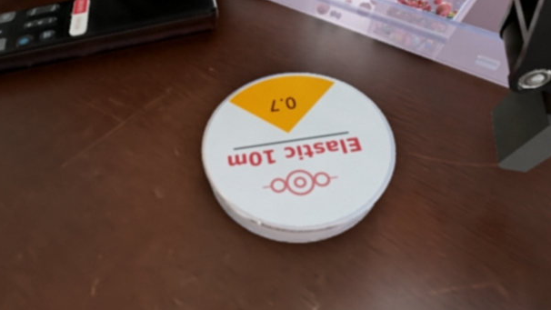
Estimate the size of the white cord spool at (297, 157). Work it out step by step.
Physical size ≈ 6.5 cm
Endpoints: (201, 157), (395, 157)
Size in the image = 395 - 201 = 194 px
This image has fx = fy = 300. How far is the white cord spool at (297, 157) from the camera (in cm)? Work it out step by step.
Distance = focal length * physical size / size in the image = 300 * 6.5 / 194 = 10.1 cm
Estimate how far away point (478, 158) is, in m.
0.11
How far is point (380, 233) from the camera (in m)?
0.10
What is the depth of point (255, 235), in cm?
10.4
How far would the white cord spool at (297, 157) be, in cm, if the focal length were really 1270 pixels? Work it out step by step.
Distance = focal length * physical size / size in the image = 1270 * 6.5 / 194 = 42.6 cm
